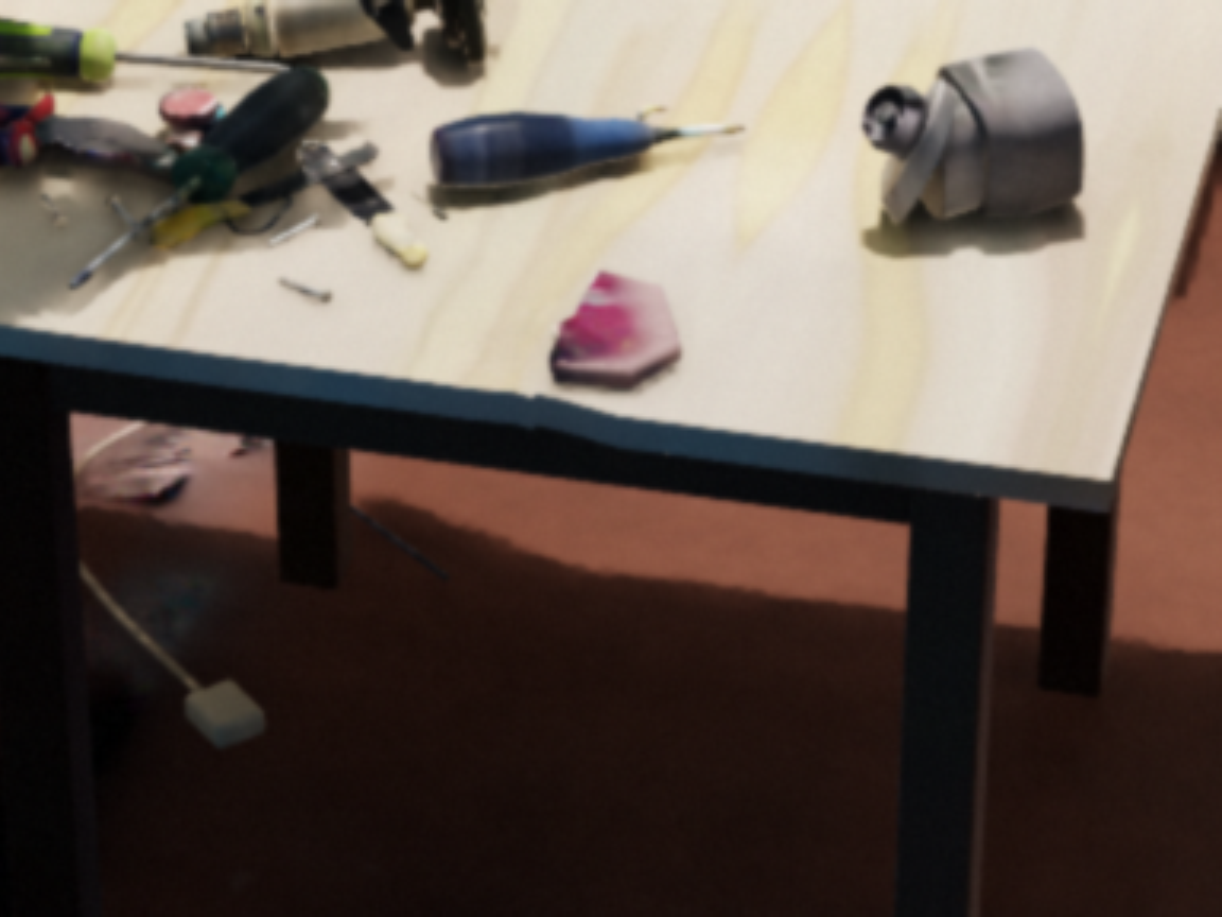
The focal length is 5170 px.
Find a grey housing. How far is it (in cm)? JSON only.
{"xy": [975, 154], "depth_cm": 251.1}
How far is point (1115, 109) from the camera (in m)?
2.634
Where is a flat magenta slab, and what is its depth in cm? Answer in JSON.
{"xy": [599, 339], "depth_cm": 243.5}
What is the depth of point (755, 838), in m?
2.953
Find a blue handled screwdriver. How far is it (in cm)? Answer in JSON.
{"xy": [548, 148], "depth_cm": 256.6}
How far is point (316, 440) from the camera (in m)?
2.525
